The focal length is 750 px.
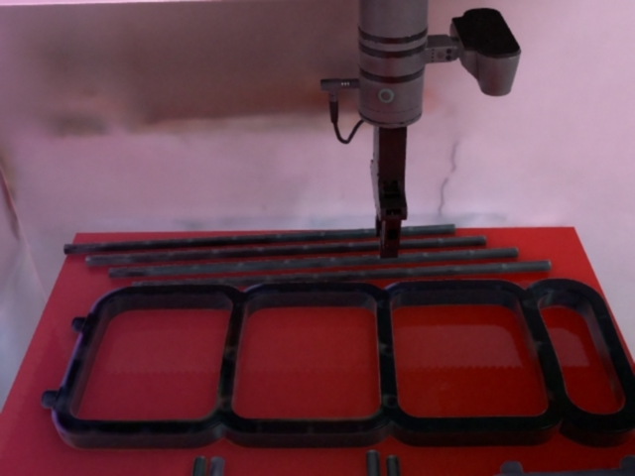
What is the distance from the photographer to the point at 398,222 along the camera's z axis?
0.687 metres

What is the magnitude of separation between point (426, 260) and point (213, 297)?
22.8cm

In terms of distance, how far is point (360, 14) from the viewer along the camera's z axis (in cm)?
59.8

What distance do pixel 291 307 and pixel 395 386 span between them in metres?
0.158

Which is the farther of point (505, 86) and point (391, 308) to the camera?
point (391, 308)

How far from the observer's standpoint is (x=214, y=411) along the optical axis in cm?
61.6

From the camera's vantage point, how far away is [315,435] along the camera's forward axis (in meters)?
0.600

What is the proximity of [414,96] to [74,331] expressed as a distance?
387mm

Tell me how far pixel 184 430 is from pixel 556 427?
0.301 meters

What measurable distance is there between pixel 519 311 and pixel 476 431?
0.159m

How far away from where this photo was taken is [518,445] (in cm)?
60.8

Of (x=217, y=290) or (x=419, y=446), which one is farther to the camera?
(x=217, y=290)

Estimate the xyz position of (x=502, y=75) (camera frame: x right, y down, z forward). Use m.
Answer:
(0.150, -0.131, 0.604)

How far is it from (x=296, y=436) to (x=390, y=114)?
0.278 m

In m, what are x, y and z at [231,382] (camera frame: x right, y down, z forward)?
(-0.074, 0.124, 0.641)

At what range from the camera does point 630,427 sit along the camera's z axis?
59.4 centimetres

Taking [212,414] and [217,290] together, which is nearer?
[212,414]

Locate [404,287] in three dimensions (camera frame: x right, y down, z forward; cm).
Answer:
(8.5, 4.8, 73.2)

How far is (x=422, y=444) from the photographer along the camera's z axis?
608 mm

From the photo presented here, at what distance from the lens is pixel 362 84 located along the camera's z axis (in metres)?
0.632

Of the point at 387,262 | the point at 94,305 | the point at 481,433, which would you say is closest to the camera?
the point at 481,433

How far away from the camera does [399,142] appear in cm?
65.7

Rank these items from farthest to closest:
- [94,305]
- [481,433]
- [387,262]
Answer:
[387,262]
[94,305]
[481,433]
